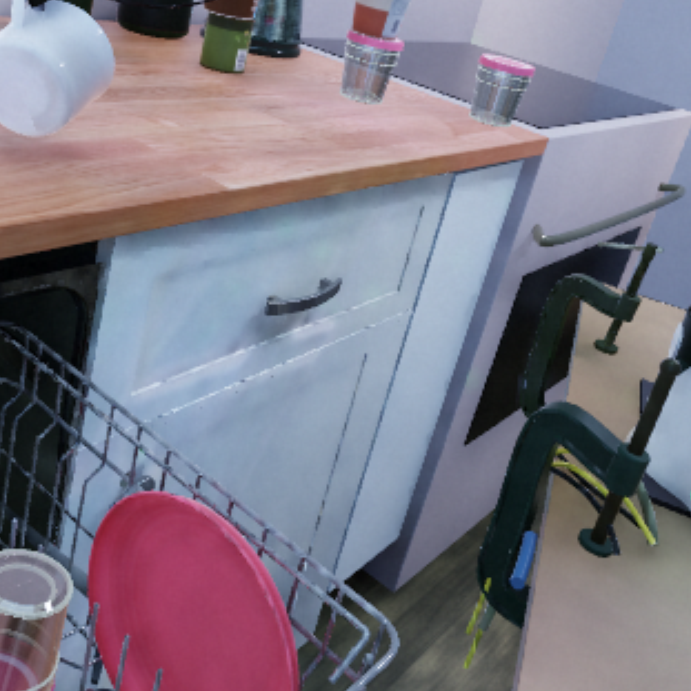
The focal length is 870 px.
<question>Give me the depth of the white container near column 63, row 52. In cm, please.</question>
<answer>about 66.4 cm</answer>
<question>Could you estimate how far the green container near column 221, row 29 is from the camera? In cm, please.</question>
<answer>about 116.3 cm</answer>
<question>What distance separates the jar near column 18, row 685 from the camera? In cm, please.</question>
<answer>about 56.9 cm</answer>
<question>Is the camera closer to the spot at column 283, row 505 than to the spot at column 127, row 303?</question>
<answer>no</answer>
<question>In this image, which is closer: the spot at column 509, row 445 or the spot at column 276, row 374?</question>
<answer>the spot at column 276, row 374</answer>
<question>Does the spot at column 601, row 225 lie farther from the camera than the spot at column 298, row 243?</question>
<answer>yes</answer>
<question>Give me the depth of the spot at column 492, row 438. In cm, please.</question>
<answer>about 178.0 cm</answer>
